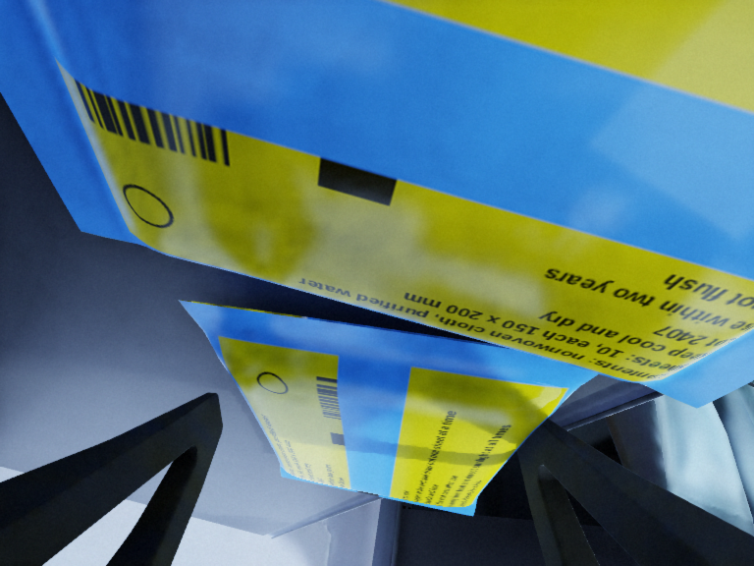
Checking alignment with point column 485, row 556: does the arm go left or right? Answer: right
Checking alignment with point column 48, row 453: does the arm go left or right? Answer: left
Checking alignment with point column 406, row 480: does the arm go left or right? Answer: right
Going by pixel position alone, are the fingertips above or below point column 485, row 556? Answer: above
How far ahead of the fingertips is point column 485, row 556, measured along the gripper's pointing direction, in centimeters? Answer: 12.0 centimeters
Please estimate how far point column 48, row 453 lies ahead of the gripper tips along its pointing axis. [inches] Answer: 4.5 inches
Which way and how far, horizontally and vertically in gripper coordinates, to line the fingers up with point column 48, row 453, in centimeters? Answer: left by 24.9 centimeters, down by 14.5 centimeters
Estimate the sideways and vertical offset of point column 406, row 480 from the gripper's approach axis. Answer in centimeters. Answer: right by 1.2 centimeters, down by 3.3 centimeters
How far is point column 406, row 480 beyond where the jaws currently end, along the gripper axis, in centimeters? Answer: 0.7 centimeters
